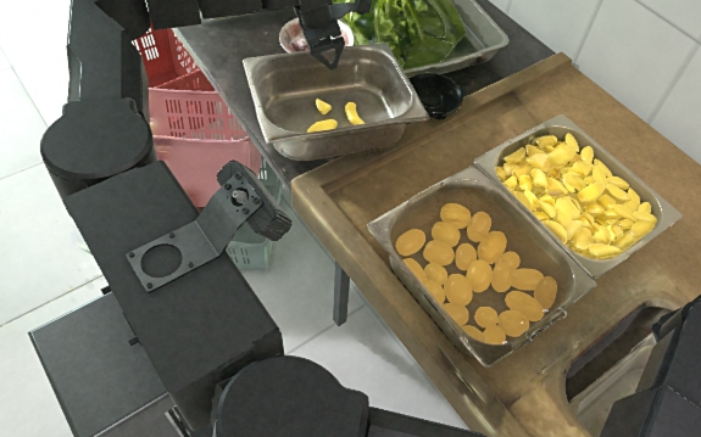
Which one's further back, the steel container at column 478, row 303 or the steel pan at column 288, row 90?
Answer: the steel pan
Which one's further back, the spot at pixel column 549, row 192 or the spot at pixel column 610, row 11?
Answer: the spot at pixel column 610, row 11
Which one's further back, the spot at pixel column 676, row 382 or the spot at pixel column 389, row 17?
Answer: the spot at pixel column 389, row 17
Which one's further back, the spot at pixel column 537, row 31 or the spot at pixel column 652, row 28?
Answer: the spot at pixel column 537, row 31
